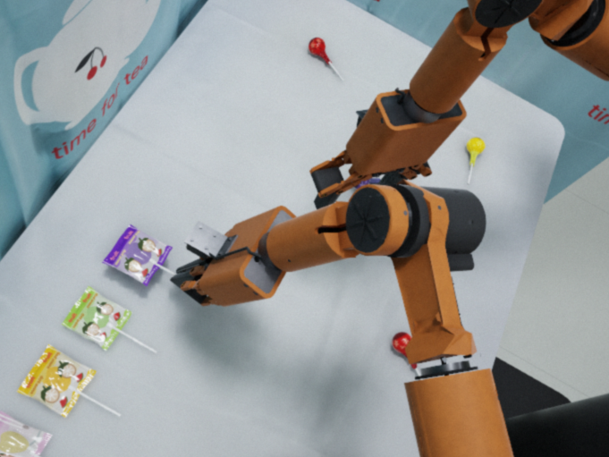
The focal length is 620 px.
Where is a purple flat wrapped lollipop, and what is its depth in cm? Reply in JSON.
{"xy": [144, 248], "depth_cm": 72.9}
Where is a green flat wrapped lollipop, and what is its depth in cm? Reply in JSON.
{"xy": [88, 319], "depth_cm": 71.1}
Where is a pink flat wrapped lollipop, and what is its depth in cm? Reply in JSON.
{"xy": [2, 443], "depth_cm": 63.9}
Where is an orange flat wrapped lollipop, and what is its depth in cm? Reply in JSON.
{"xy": [60, 379], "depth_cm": 67.8}
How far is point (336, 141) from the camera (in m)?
0.904
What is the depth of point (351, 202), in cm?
45.7
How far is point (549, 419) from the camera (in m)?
0.799
